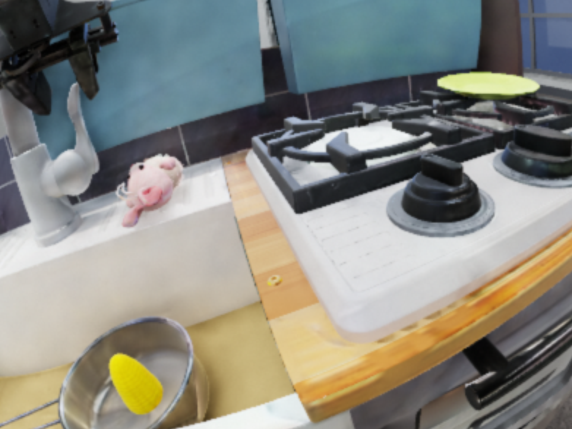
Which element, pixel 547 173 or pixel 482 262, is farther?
pixel 547 173

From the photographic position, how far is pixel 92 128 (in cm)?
25.2

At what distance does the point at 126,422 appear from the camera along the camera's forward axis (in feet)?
0.58

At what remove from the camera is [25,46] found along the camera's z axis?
136 millimetres

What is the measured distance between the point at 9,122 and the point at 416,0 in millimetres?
378

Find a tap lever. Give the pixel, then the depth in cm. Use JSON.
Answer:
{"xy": [73, 176], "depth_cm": 21.9}

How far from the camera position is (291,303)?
0.403 feet

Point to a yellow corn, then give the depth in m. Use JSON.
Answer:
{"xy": [142, 387], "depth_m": 0.180}

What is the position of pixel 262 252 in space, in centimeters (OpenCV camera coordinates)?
(-1.1, 1.8, 15.9)

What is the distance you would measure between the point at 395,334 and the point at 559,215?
9.3 centimetres

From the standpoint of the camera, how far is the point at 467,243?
10.9cm

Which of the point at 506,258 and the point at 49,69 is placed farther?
the point at 49,69

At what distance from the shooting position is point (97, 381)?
201 millimetres

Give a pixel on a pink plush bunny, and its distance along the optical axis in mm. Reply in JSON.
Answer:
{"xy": [147, 183], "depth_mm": 221}

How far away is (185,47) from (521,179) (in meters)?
0.26

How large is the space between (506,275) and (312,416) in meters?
0.09

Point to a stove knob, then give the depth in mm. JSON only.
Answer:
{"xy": [543, 151], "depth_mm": 135}

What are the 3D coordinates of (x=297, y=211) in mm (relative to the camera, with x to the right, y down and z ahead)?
(6, -1, 158)

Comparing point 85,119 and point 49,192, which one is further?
point 85,119

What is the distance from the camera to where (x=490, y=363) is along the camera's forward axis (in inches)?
5.02

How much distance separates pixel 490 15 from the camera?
0.28 meters
